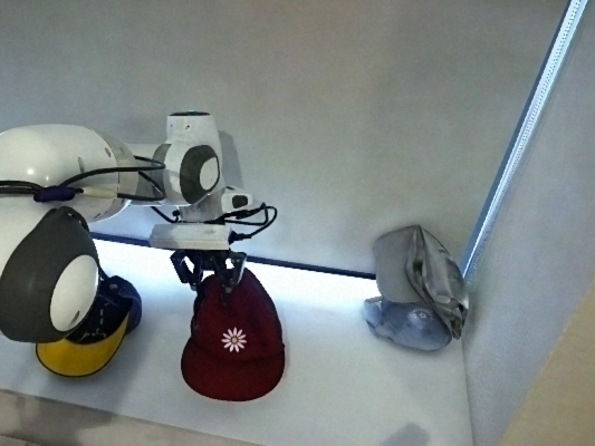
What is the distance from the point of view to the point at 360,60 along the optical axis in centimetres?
102.6

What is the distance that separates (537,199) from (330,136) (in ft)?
1.307

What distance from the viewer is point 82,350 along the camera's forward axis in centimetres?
109.3

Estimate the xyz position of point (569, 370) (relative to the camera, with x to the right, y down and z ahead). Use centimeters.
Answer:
(39.2, 21.3, 82.1)

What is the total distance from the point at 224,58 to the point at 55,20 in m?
0.313

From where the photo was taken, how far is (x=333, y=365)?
3.861 feet

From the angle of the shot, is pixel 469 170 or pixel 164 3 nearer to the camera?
pixel 164 3

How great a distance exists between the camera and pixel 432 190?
1.199 metres

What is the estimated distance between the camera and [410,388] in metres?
1.153

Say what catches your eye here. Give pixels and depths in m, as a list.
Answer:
- grey cap (412, 279): 1.267 m
- maroon cap (253, 359): 1.048 m

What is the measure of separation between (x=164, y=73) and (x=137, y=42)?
0.227 feet

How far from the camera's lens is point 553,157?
94.4 centimetres

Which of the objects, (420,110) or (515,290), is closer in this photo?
(515,290)

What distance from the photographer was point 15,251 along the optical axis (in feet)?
1.541

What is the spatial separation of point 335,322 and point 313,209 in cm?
25.8

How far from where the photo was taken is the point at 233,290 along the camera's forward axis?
42.53 inches

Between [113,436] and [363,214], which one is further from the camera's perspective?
[363,214]

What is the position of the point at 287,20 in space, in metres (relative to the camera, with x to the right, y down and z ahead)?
(-0.017, -0.349, 0.993)
